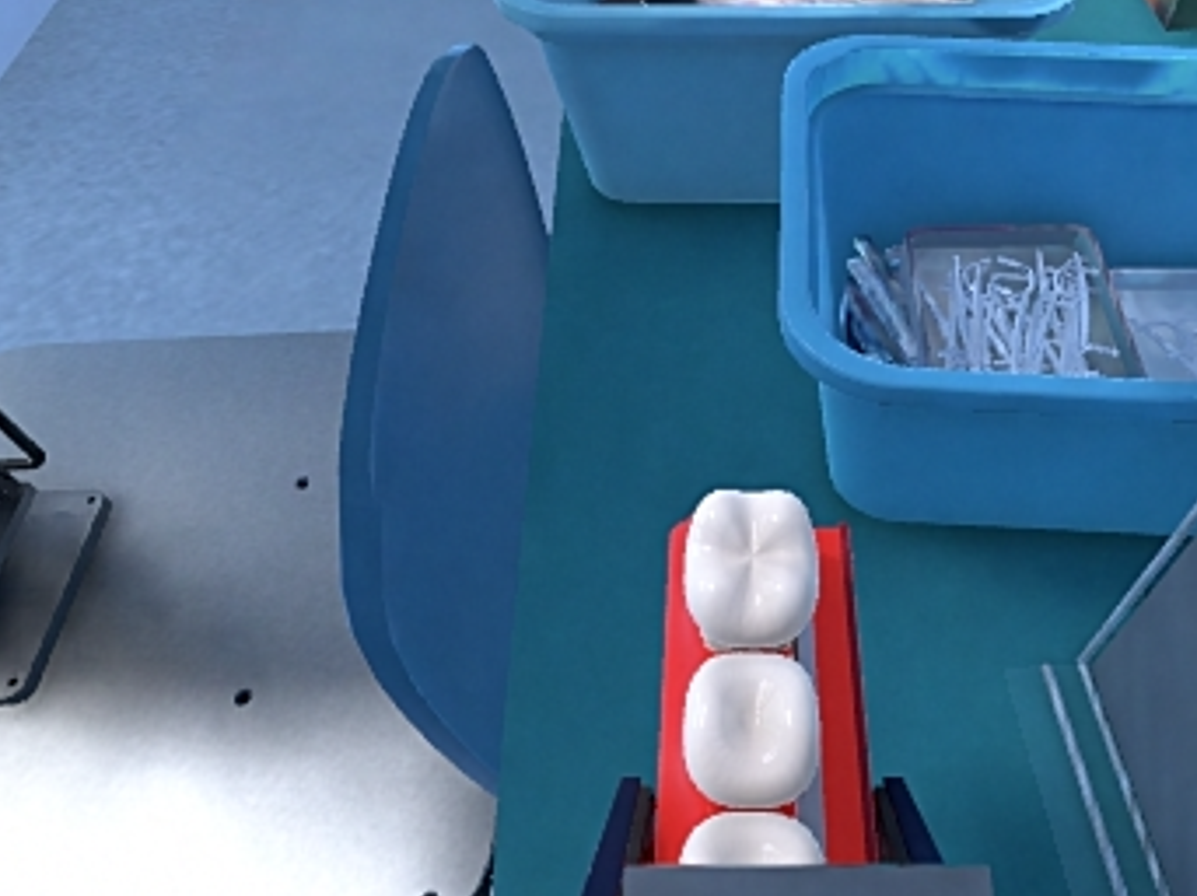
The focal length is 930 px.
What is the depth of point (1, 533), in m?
0.71
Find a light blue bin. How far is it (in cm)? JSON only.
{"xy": [722, 106], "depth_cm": 39.7}
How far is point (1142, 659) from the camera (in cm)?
26.7
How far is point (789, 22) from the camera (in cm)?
35.0
